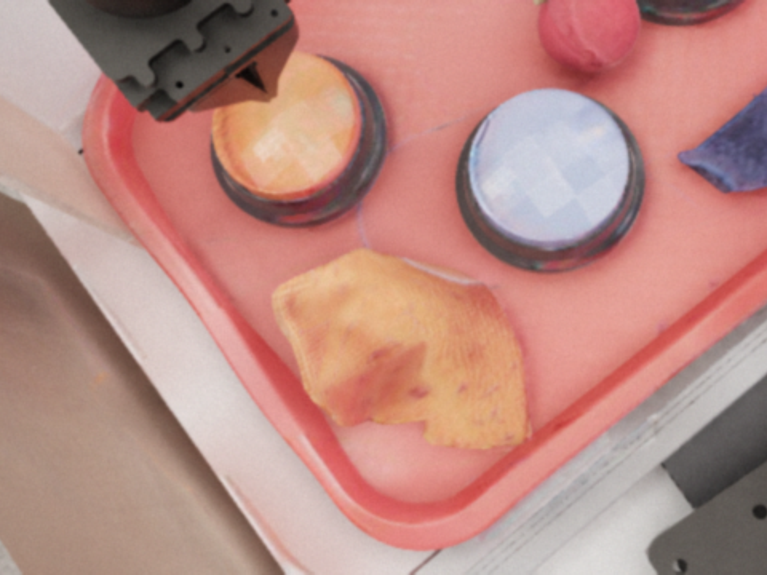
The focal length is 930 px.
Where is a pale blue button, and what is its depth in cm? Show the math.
Pixel: (556, 166)
Endpoints: (455, 182), (645, 182)
Size in the image = 645 - 455 = 190 px
Actual size ~ 8.8 cm
Depth = focal length * actual size / size in the image = 930 * 8.8 / 190 = 43.1 cm
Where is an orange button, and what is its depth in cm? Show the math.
Pixel: (298, 149)
Endpoints: (230, 198), (375, 91)
Size in the image = sqrt((375 - 230)**2 + (198 - 91)**2) = 180 px
Actual size ~ 8.8 cm
Depth = focal length * actual size / size in the image = 930 * 8.8 / 180 = 45.5 cm
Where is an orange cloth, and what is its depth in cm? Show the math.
Pixel: (350, 325)
Endpoints: (276, 321), (525, 372)
Size in the image = sqrt((525 - 276)**2 + (372 - 321)**2) = 254 px
Actual size ~ 11.4 cm
Depth = focal length * actual size / size in the image = 930 * 11.4 / 254 = 41.7 cm
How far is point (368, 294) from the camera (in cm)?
42.2
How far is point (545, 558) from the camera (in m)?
0.405
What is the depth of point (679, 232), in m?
0.431
